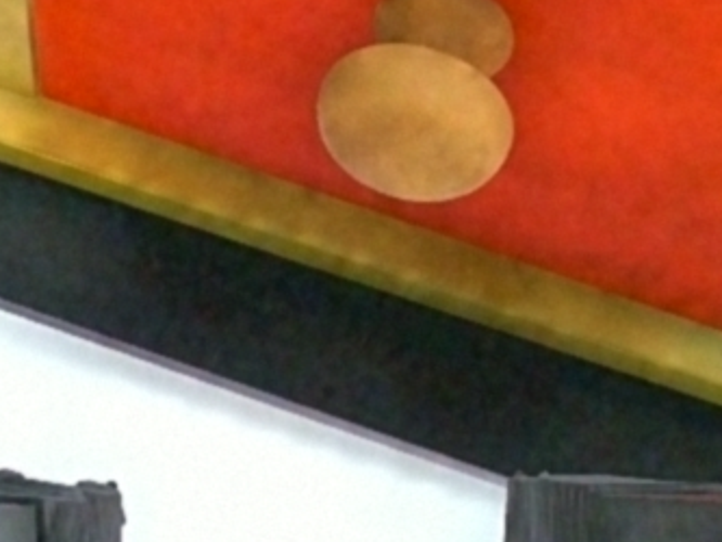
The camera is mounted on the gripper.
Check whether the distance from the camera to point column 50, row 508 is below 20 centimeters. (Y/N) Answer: Y
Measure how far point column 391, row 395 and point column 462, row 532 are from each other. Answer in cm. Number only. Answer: 2.5
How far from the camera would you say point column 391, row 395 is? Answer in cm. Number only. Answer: 19.3
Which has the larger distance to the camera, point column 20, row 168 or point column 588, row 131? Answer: point column 20, row 168
